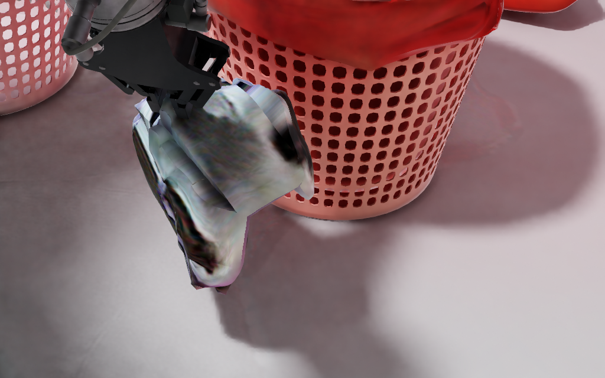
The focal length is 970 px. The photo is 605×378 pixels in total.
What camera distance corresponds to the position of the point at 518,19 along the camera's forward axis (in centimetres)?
114.2

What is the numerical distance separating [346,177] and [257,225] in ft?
0.298

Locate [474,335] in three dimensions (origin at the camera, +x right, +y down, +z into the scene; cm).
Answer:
(13.7, 11.7, 77.3)

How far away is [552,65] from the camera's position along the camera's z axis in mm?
1071

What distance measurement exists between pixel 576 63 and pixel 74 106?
54.5cm

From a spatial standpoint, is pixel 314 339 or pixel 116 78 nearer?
pixel 116 78

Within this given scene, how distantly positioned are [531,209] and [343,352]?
0.808ft

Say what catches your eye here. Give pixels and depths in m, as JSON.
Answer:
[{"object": "towel", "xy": [204, 192], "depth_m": 0.646}]

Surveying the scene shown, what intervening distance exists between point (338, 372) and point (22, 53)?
0.523m

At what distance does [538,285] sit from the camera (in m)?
0.814

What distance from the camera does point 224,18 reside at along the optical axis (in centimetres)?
75.0

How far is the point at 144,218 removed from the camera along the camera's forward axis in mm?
856

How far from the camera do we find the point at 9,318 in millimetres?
768

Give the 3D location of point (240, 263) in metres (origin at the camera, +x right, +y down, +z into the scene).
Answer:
(-0.043, 0.052, 0.675)

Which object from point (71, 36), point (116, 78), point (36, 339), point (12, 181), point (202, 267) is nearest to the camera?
point (71, 36)

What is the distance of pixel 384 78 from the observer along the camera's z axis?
0.734 meters

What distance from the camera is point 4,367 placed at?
737 millimetres

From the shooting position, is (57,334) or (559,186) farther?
(559,186)
